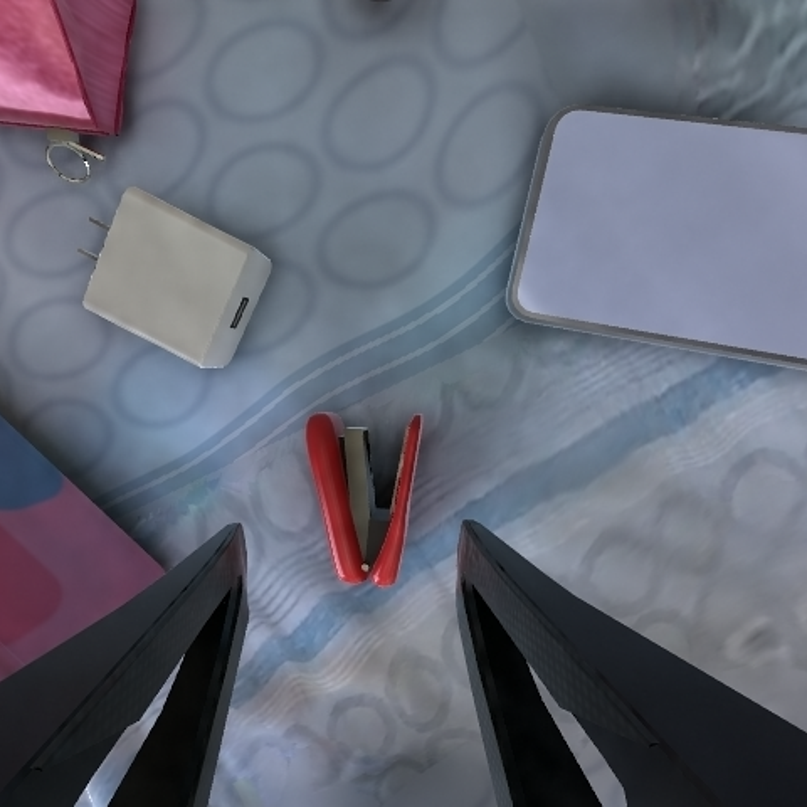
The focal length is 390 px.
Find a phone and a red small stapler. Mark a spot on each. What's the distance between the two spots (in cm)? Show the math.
Phone: pixel (604, 190), depth ≈ 13.7 cm
Red small stapler: pixel (348, 464), depth ≈ 14.5 cm
Difference in the image plane ≈ 13.3 cm
Depth difference = 14.5 - 13.7 = 0.8 cm
Distance = √(difference in the image plane² + depth difference²) = √(13.3² + 0.8²) = 13.3 cm
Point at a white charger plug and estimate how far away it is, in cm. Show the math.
Pixel: (180, 293)
Edge pixels: (136, 334), (196, 218)
Apparent span = √((196 - 136)² + (334 - 218)²) = 131 px
Physical span ≈ 4.7 cm
Depth = focal length × physical span / apparent span = 390 × 4.7 / 131 = 14.0 cm
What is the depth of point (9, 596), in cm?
11.8
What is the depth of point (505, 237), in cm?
15.4
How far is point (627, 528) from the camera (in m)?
0.15
